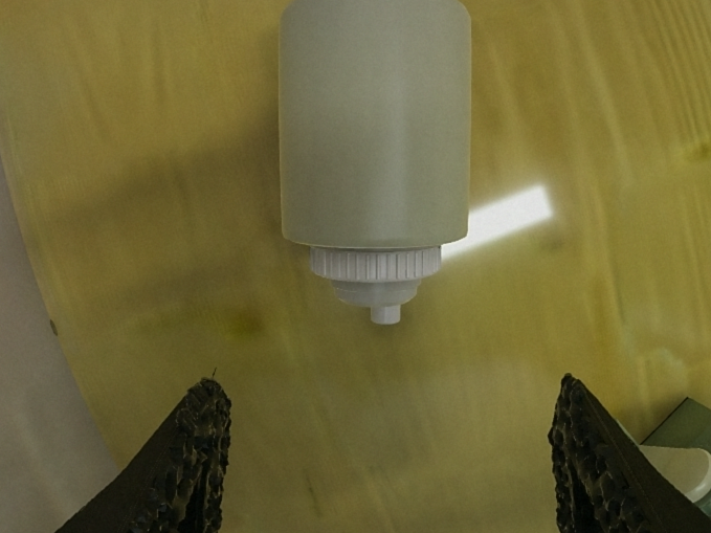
[request] Could you tell me how far apart pixel 631,256 and pixel 91,187 really are, in millimetres? Tell me briefly.
[reply] As the crow flies, pixel 631,256 to pixel 91,187 is 217 millimeters.
[request] Does pixel 167,325 fall at a range of less than 300 millimeters from the camera? Write 1 for yes and 0 for no.
[reply] 1
[request] What's the distance to pixel 631,256 from the camera position, in millimetres? Tell me briefly.
[reply] The depth of pixel 631,256 is 192 millimeters.
